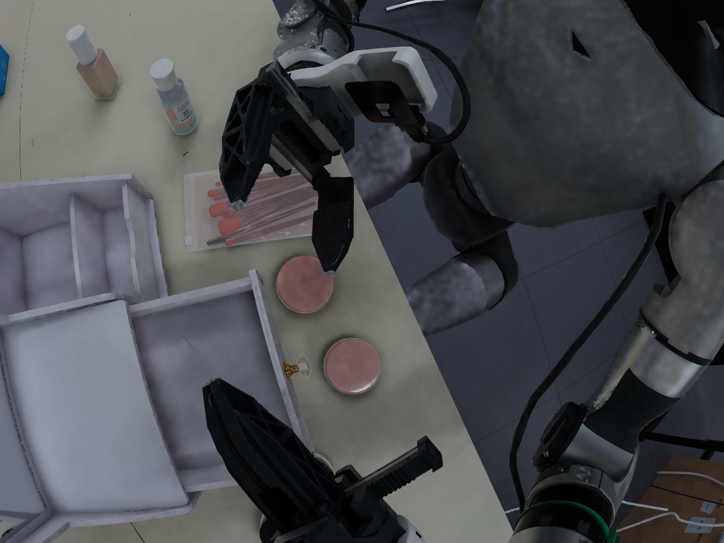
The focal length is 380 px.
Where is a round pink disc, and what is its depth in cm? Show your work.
Location: (313, 293)
Edge pixels: (285, 263), (322, 306)
Span in the image = sqrt((322 - 285)^2 + (306 - 263)^2) = 57 px
Actual span ≈ 5.4 cm
Depth = focal length * actual span / span in the image = 380 * 5.4 / 57 = 36.0 cm
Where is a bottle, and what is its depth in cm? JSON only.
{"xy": [101, 76], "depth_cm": 31.2}
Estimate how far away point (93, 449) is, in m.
0.180
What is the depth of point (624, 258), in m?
1.474
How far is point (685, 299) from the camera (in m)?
0.168
